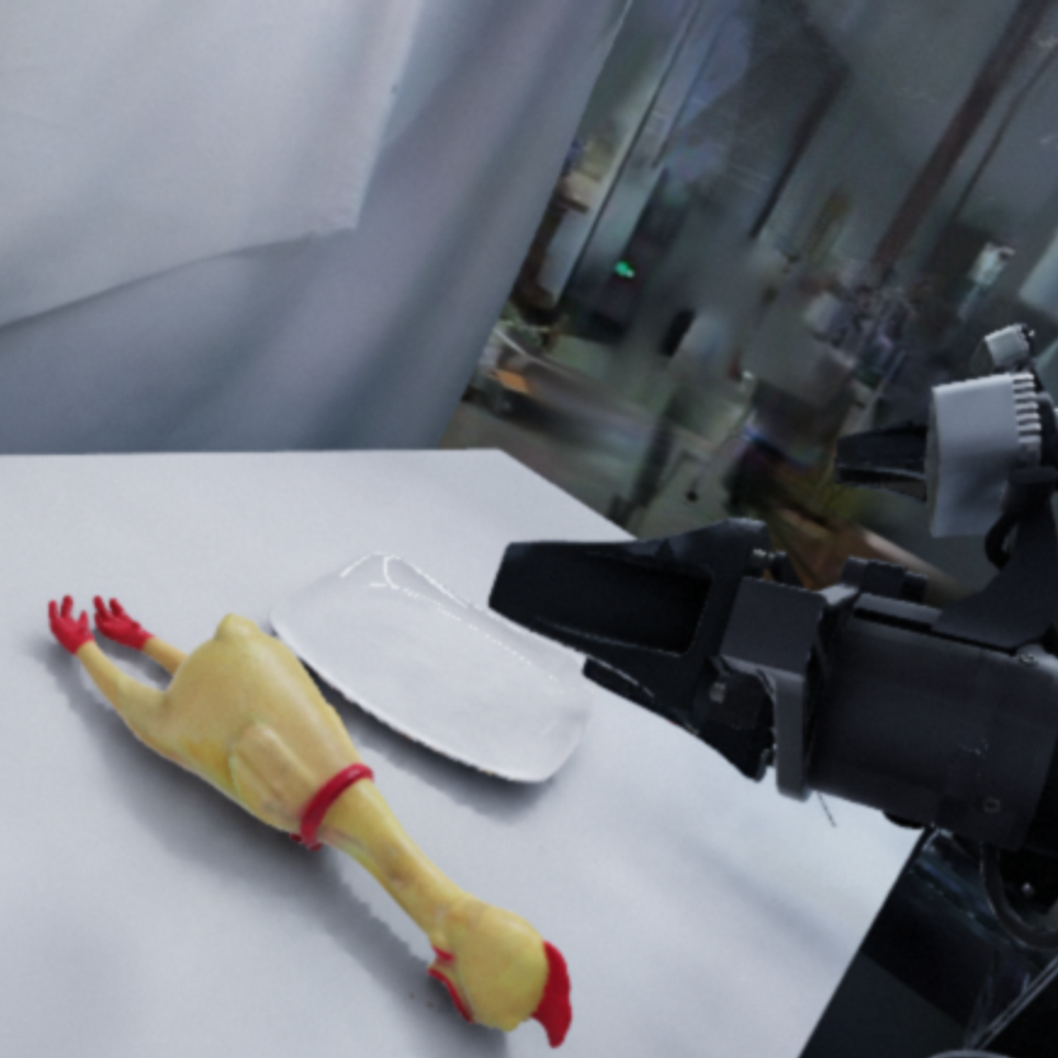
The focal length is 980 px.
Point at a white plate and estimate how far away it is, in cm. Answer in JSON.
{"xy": [436, 699], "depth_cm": 71.4}
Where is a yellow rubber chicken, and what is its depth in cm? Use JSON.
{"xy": [254, 679], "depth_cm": 51.7}
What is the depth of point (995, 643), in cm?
25.9
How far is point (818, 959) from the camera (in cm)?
63.8
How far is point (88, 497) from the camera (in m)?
0.78
